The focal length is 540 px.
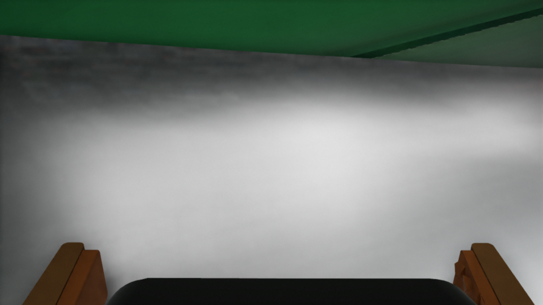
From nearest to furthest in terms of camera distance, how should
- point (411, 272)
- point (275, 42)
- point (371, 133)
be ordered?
point (411, 272) < point (371, 133) < point (275, 42)

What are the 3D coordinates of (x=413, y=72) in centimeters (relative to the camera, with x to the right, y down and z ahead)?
(4.0, -2.3, 15.2)

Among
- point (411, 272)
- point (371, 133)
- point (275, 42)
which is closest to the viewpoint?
point (411, 272)

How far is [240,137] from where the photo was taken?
138 mm

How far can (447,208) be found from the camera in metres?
0.126

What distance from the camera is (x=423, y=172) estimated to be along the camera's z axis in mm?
132

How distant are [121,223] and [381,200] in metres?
0.060

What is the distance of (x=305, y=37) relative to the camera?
170 mm

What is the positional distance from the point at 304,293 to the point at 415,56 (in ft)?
0.474

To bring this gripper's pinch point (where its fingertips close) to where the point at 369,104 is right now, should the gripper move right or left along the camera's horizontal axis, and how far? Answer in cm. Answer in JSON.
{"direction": "right", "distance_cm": 2.5}

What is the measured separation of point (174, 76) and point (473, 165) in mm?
82

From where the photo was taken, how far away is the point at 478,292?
9.6 centimetres

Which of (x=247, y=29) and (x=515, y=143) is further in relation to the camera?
(x=247, y=29)

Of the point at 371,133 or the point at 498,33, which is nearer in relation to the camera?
the point at 371,133

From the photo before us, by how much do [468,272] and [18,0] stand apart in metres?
0.161

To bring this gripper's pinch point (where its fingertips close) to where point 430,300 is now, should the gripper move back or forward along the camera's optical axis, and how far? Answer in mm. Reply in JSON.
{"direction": "back", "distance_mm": 78}

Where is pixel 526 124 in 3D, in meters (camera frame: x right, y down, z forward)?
(0.066, -0.007, 0.140)

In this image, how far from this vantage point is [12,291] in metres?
0.115

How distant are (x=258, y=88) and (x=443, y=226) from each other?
6.0cm

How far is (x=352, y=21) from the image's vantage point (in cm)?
17.4

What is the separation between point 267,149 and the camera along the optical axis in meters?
0.136

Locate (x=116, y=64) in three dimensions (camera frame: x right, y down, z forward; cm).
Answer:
(-4.4, -2.5, 15.3)

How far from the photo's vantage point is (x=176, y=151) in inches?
5.33

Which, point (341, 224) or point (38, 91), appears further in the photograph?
point (38, 91)

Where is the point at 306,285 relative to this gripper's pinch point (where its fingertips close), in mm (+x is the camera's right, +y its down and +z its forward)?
(1, -16, -75)

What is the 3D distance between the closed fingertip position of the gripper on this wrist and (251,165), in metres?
0.033

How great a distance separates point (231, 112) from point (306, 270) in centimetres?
4.7
